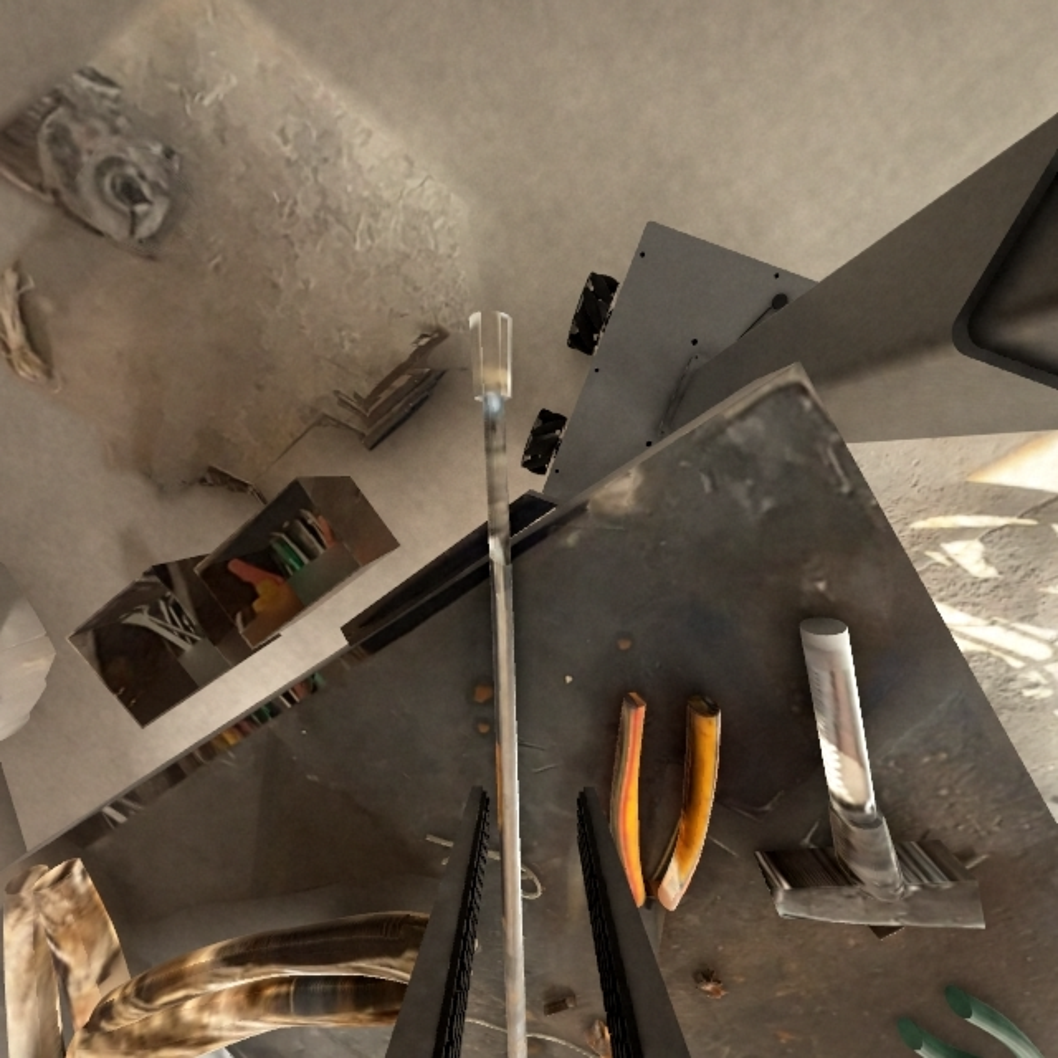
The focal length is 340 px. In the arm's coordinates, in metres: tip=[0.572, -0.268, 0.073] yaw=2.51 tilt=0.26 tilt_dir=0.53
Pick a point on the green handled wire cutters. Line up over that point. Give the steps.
Green handled wire cutters: pixel (987, 1019)
Where the gripper would land: (544, 690)
Offset right in the picture ≈ 0.274 m
Offset up in the picture ≈ -0.197 m
Picture right, in the arm's axes = (cos(yaw), sin(yaw)) = (cos(2.51), sin(2.51)) = (-0.807, 0.590)
Picture up, in the arm's axes = (-sin(yaw), cos(yaw)) = (-0.590, -0.807)
Move = offset right × picture right + offset up × picture up = 0.274 × (-0.807, 0.590) + (-0.197) × (-0.590, -0.807) = (-0.105, 0.321) m
New position = tip + move = (0.572, -0.268) + (-0.105, 0.321) = (0.467, 0.053) m
Distance to move = √((-0.105)² + 0.321²) = 0.338 m
Already lined up (within 0.02 m)? 0.338 ≥ 0.02, so no
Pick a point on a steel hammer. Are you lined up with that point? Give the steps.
Steel hammer: pixel (900, 875)
Where the gripper would land: (544, 690)
Offset right in the picture ≈ 0.193 m
Offset up in the picture ≈ -0.079 m
Picture right, in the arm's axes = (cos(yaw), sin(yaw)) = (cos(2.51), sin(2.51)) = (-0.807, 0.590)
Picture up, in the arm's axes = (-sin(yaw), cos(yaw)) = (-0.590, -0.807)
Move = offset right × picture right + offset up × picture up = 0.193 × (-0.807, 0.590) + (-0.079) × (-0.590, -0.807) = (-0.109, 0.178) m
New position = tip + move = (0.572, -0.268) + (-0.109, 0.178) = (0.463, -0.090) m
Distance to move = √((-0.109)² + 0.178²) = 0.209 m
Lined up (within 0.02 m)? 0.209 ≥ 0.02, so no
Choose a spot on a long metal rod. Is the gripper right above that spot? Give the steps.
Long metal rod: pixel (496, 324)
Where the gripper would land: (544, 690)
Offset right in the picture ≈ -0.025 m
Offset up in the picture ≈ 0.205 m
Picture right, in the arm's axes = (cos(yaw), sin(yaw)) = (cos(2.51), sin(2.51)) = (-0.807, 0.590)
Picture up, in the arm's axes = (-sin(yaw), cos(yaw)) = (-0.590, -0.807)
Move = offset right × picture right + offset up × picture up = -0.025 × (-0.807, 0.590) + 0.205 × (-0.590, -0.807) = (-0.101, -0.180) m
New position = tip + move = (0.572, -0.268) + (-0.101, -0.180) = (0.471, -0.448) m
Distance to move = √((-0.101)² + (-0.180)²) = 0.206 m
Lined up (within 0.02 m)? 0.206 ≥ 0.02, so no
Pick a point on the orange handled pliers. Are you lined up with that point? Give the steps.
Orange handled pliers: pixel (693, 837)
Where the gripper would land: (544, 690)
Offset right in the picture ≈ 0.089 m
Offset up in the picture ≈ -0.080 m
Picture right, in the arm's axes = (cos(yaw), sin(yaw)) = (cos(2.51), sin(2.51)) = (-0.807, 0.590)
Picture up, in the arm's axes = (-sin(yaw), cos(yaw)) = (-0.590, -0.807)
Move = offset right × picture right + offset up × picture up = 0.089 × (-0.807, 0.590) + (-0.080) × (-0.590, -0.807) = (-0.025, 0.117) m
New position = tip + move = (0.572, -0.268) + (-0.025, 0.117) = (0.547, -0.151) m
Distance to move = √((-0.025)² + 0.117²) = 0.120 m
Lined up (within 0.02 m)? 0.120 ≥ 0.02, so no
